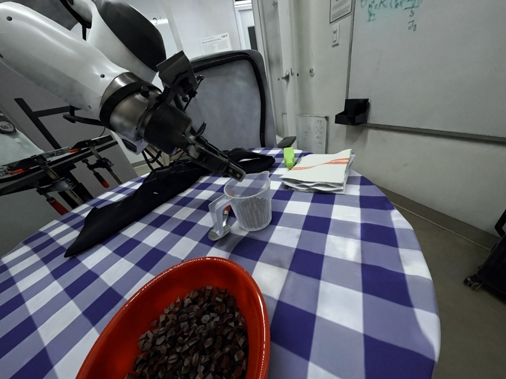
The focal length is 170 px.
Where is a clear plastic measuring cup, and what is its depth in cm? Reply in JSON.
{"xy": [253, 194], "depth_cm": 35.0}
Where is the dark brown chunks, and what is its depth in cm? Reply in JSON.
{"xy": [214, 367], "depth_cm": 15.1}
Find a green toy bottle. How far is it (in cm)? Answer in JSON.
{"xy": [289, 162], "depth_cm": 48.9}
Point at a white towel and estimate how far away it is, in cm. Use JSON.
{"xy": [311, 172], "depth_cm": 40.3}
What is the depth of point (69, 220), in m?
0.506
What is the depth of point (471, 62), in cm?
73.2
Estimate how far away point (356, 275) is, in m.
0.214
